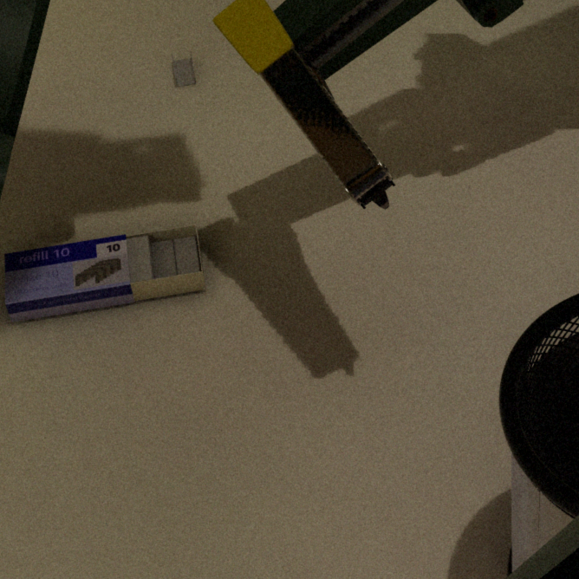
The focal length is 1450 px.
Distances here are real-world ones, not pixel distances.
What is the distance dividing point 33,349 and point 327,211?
13.6 cm

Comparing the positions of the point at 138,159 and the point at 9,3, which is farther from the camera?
the point at 138,159

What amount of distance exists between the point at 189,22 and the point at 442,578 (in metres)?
0.334

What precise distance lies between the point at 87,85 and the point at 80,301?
0.146m

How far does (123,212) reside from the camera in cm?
62.4

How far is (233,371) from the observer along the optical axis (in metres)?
0.558

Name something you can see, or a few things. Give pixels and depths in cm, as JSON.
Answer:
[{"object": "yellow-tipped stapler", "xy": [300, 99], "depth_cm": 49.5}, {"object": "grey staple strip", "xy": [186, 68], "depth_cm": 68.6}]

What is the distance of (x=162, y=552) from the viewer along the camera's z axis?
50.5 centimetres

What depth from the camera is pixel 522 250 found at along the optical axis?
58.8 centimetres

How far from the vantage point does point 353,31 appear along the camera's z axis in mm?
542

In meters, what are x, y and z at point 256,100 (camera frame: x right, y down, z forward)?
(-0.015, -0.087, 0.667)

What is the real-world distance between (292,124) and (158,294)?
11.6 cm

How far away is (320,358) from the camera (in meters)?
0.559

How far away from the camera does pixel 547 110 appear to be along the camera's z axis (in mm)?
644

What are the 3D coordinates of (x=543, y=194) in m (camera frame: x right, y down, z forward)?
(0.106, -0.040, 0.609)

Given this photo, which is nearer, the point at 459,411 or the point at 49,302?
the point at 459,411

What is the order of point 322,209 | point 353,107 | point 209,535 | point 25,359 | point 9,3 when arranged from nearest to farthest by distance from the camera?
point 9,3
point 209,535
point 25,359
point 322,209
point 353,107

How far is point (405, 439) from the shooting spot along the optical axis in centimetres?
52.9
